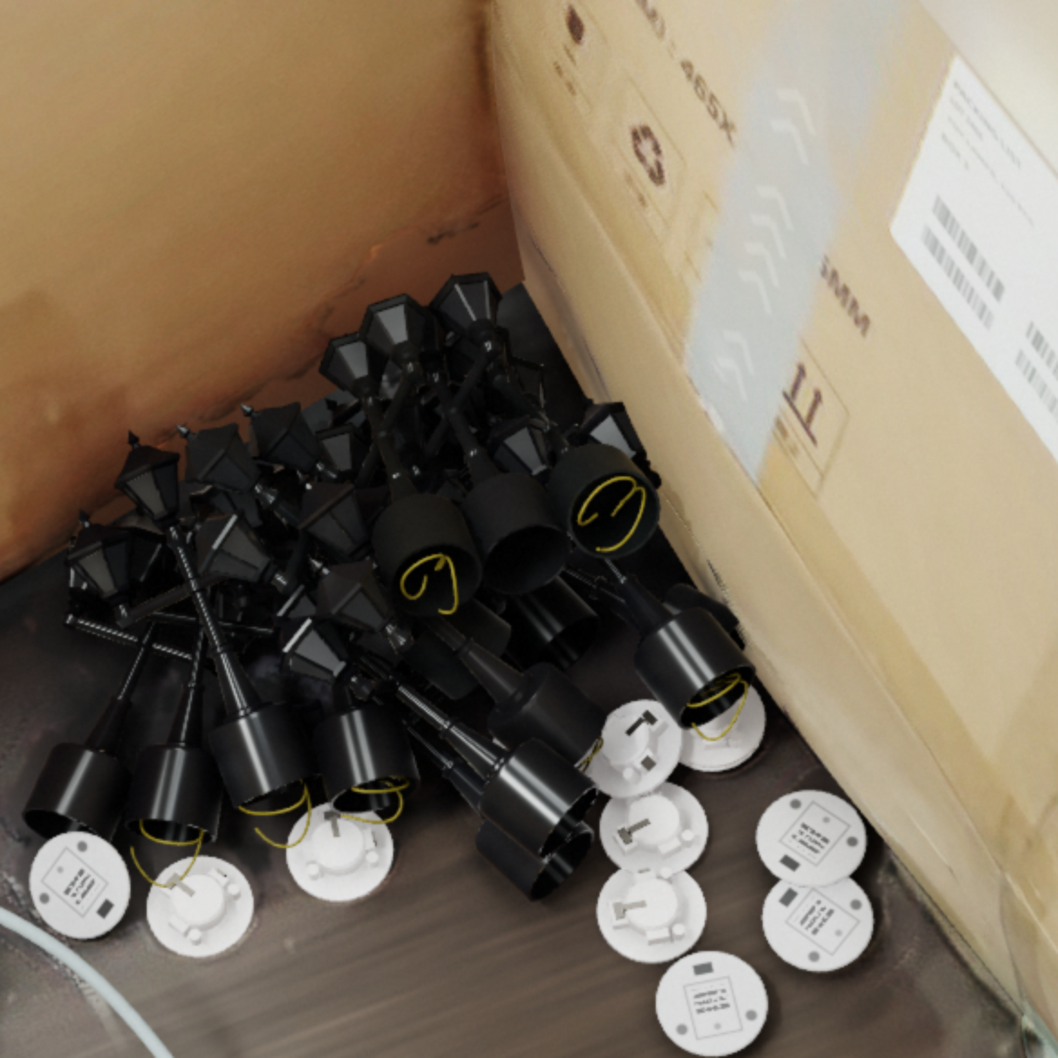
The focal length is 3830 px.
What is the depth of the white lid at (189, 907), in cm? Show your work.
Actual size ≈ 3.9 cm
Opposite edges: (146, 907), (253, 907)
Apparent size = 253 − 146 = 107 px
Depth = focal length × actual size / apparent size = 3830 × 3.9 / 107 = 139.6 cm
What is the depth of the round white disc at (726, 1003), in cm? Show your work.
Actual size ≈ 3.9 cm
Opposite edges: (656, 1003), (768, 1003)
Apparent size = 768 − 656 = 112 px
Depth = focal length × actual size / apparent size = 3830 × 3.9 / 112 = 133.4 cm
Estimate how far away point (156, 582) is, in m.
1.45
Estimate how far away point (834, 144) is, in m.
1.11
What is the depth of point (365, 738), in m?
1.35
